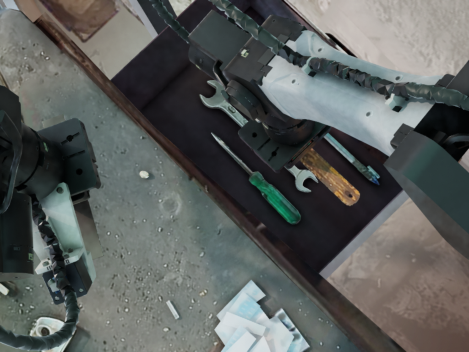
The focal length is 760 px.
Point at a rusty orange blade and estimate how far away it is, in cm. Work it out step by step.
Location: (320, 168)
Opposite edges: (324, 184), (337, 171)
Apparent size = √((337 − 324)² + (184 − 171)²) = 18 px
Actual size ≈ 2.2 cm
Distance from the camera = focal length × actual size ÷ apparent size = 760 × 2.2 ÷ 18 = 92.9 cm
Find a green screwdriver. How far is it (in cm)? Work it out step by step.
Location: (273, 194)
Opposite edges: (211, 132), (298, 222)
Apparent size = √((298 − 211)² + (222 − 132)²) = 125 px
Actual size ≈ 16.9 cm
Distance from the camera = focal length × actual size ÷ apparent size = 760 × 16.9 ÷ 125 = 102.8 cm
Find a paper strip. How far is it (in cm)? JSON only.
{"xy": [241, 344], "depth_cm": 74.8}
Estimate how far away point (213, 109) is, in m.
1.04
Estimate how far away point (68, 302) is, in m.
0.58
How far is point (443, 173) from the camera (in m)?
0.48
